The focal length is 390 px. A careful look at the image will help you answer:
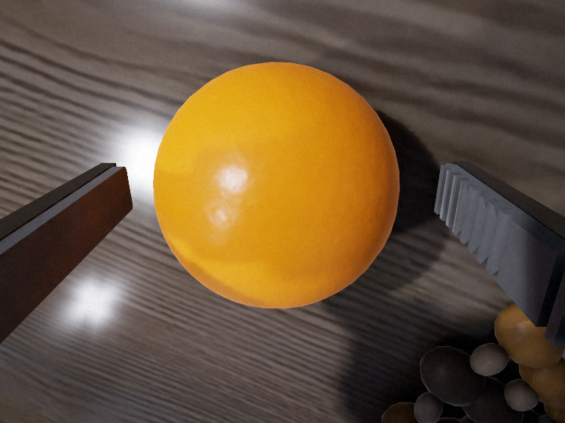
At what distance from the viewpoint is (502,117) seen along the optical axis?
0.11 metres

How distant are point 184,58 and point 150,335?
108 mm

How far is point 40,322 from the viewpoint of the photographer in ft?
0.56

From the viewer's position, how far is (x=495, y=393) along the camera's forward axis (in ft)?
0.39

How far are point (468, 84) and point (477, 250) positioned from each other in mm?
53

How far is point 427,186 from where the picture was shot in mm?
116

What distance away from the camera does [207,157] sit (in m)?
0.07

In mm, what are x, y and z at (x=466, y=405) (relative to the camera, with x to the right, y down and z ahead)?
(56, 59, 119)

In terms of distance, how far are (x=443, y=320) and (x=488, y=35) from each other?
3.37 inches

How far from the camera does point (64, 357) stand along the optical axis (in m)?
0.17

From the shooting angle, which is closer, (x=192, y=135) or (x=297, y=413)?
(x=192, y=135)

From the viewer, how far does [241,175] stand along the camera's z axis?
0.221ft

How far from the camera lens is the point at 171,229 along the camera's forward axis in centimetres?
7.8

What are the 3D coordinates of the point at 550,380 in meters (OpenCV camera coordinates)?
(0.075, 0.047, 0.109)

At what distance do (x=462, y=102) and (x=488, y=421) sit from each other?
9.4cm

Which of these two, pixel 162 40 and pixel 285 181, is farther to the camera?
pixel 162 40

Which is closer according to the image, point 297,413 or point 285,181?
point 285,181
